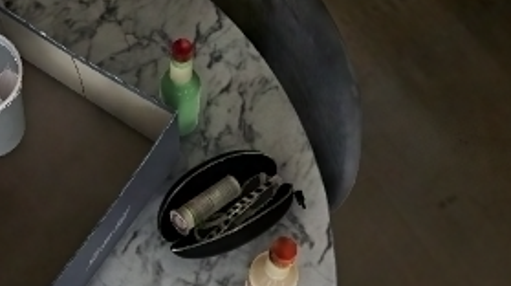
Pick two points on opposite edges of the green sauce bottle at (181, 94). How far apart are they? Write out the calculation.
True size: about 4.6 cm
Edges: (159, 93), (199, 96)
Size in the image = sqrt((199 - 159)^2 + (96 - 93)^2) = 40 px
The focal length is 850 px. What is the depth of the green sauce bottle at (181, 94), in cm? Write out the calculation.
Depth = focal length * true size / size in the image = 850 * 4.6 / 40 = 97.7 cm
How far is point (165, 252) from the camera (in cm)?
98.7
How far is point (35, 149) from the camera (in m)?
1.049
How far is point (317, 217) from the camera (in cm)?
100.1
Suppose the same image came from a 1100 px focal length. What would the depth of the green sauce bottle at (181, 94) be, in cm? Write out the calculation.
Depth = focal length * true size / size in the image = 1100 * 4.6 / 40 = 126.5 cm
